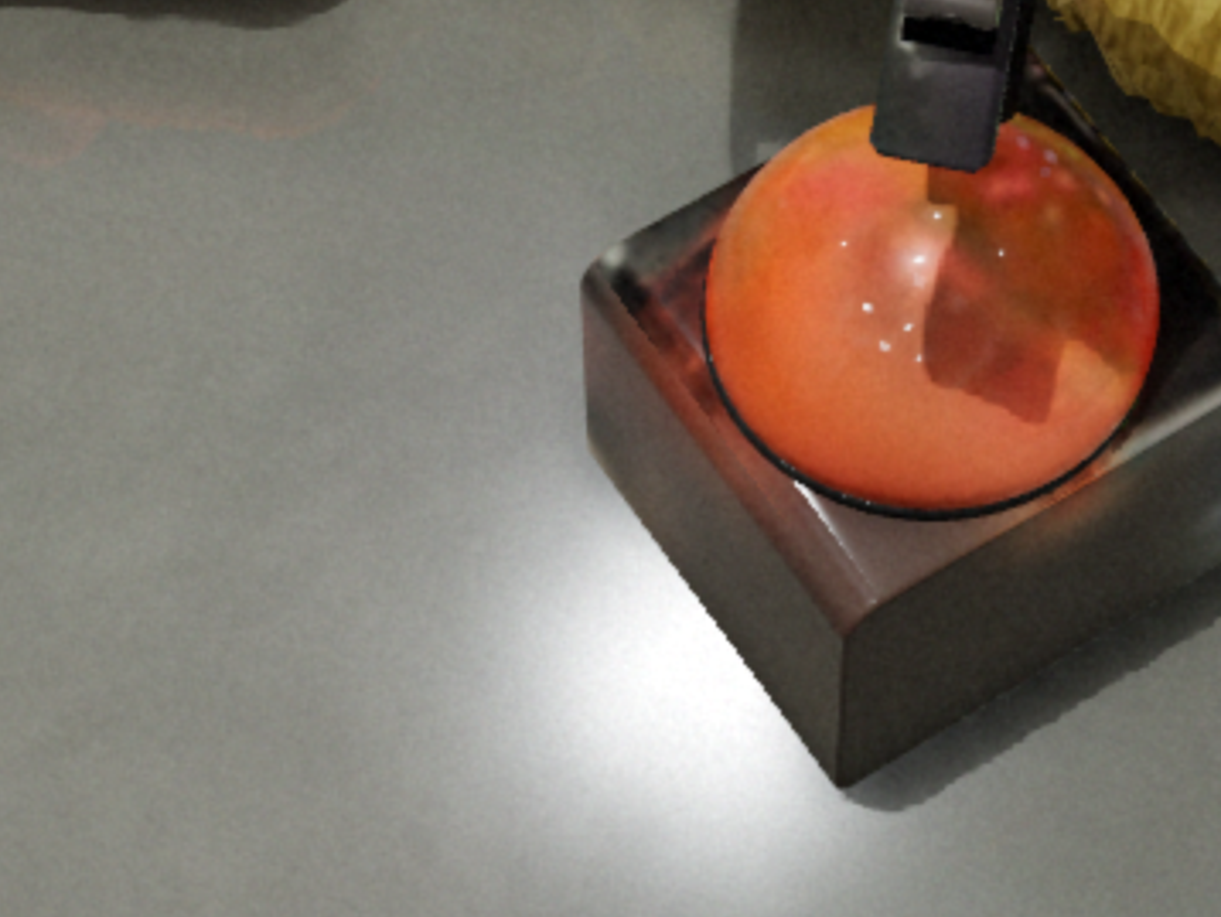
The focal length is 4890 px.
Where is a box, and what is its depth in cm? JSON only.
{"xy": [864, 448], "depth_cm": 93.2}
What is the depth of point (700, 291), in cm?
96.9
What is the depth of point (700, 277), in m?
0.970
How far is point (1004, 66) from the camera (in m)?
0.856
